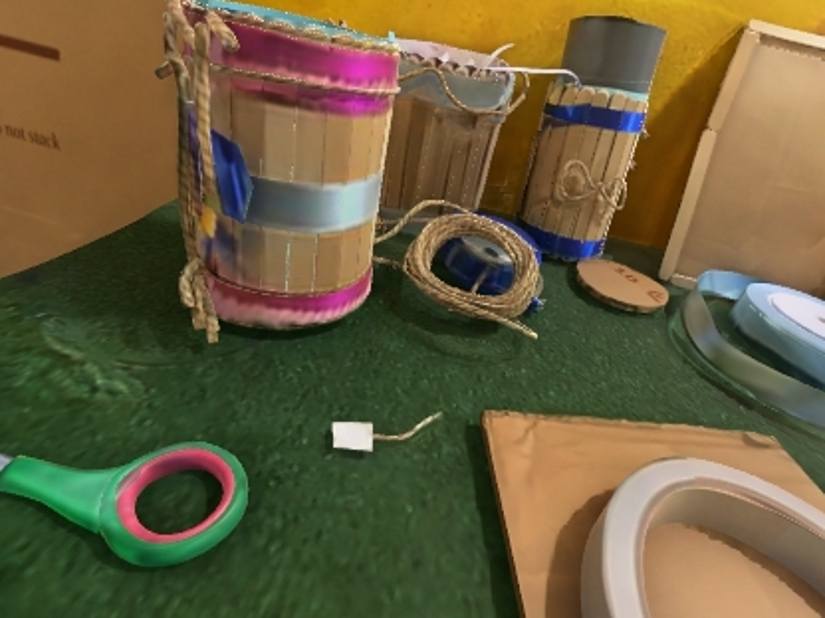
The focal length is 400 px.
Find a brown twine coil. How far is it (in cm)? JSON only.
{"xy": [463, 220], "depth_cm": 23.5}
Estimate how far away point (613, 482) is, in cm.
14.1
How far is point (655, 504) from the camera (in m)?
0.117
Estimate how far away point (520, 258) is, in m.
0.221
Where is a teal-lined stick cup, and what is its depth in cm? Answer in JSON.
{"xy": [264, 169], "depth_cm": 14.3}
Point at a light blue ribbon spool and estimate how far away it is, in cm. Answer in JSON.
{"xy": [800, 319], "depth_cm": 23.6}
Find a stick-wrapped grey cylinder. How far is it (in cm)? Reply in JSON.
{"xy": [558, 214], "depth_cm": 28.8}
